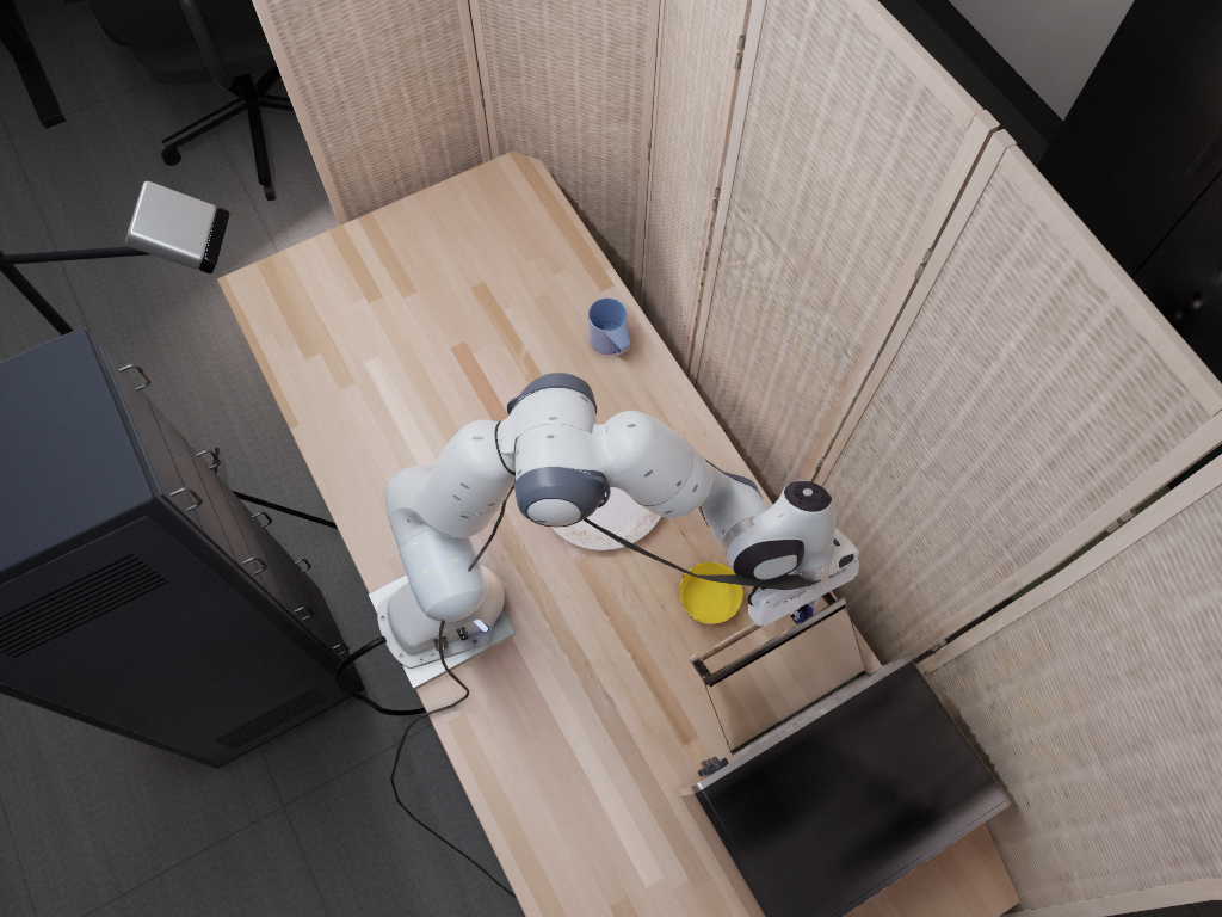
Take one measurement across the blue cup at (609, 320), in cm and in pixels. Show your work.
Actual size: about 11.9 cm
Edges: (609, 297), (609, 354)
Apparent size = 354 - 297 = 57 px
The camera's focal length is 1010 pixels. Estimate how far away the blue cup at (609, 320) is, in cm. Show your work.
Distance = focal length * actual size / apparent size = 1010 * 11.9 / 57 = 210.9 cm
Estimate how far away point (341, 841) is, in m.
2.44
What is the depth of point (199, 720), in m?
2.11
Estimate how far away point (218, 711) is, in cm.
211.9
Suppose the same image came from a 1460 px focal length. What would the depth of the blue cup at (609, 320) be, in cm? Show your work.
Distance = focal length * actual size / apparent size = 1460 * 11.9 / 57 = 304.8 cm
